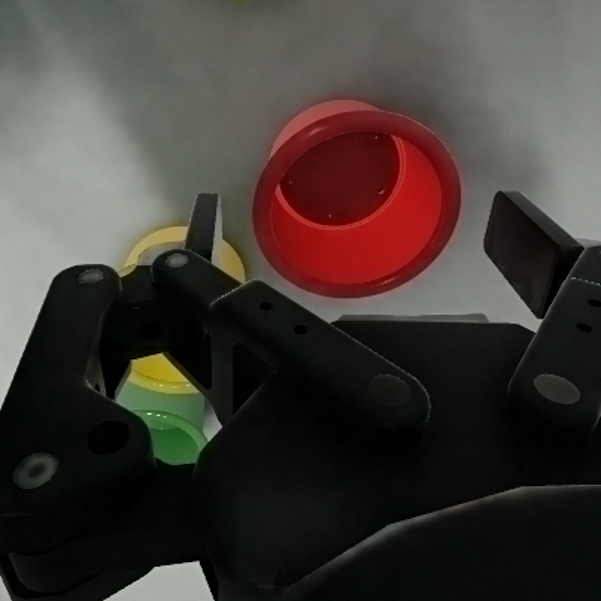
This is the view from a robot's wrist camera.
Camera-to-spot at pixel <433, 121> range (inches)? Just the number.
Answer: 7.7
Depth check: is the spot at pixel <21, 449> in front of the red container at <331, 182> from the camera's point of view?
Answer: Yes
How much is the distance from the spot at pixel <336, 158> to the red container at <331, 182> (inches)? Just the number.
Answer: 0.4
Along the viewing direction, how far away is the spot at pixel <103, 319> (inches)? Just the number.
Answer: 3.9
